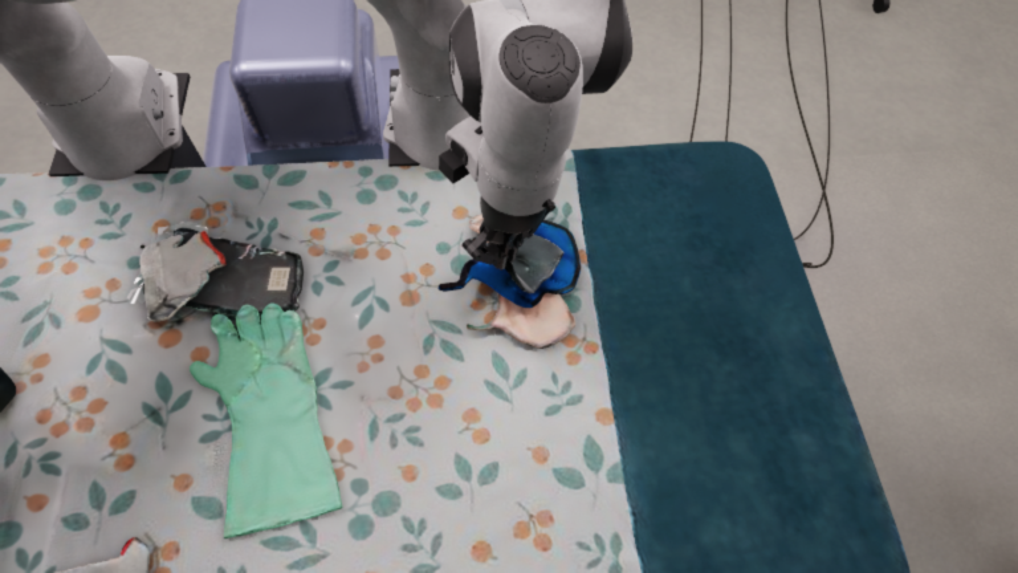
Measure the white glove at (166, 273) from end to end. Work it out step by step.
Actual span: about 11.2 cm
Endpoints: (144, 294), (209, 237)
Apparent span = sqrt((209 - 144)^2 + (294 - 237)^2) = 86 px
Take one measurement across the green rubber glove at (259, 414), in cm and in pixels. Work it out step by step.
Actual span: about 27.5 cm
Endpoints: (237, 315), (284, 525)
Apparent span = sqrt((284 - 237)^2 + (525 - 315)^2) = 215 px
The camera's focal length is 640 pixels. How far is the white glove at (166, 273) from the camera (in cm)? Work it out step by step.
Distance = focal length * actual span / apparent span = 640 * 11.2 / 86 = 83.3 cm
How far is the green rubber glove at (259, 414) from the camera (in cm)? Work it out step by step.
Distance = focal length * actual span / apparent span = 640 * 27.5 / 215 = 81.9 cm
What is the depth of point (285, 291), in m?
0.877
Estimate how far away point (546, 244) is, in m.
0.914
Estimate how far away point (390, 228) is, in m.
0.947
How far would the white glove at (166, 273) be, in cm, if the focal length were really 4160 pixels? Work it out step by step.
Distance = focal length * actual span / apparent span = 4160 * 11.2 / 86 = 541.8 cm
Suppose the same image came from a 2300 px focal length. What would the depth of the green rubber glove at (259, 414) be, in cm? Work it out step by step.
Distance = focal length * actual span / apparent span = 2300 * 27.5 / 215 = 294.2 cm
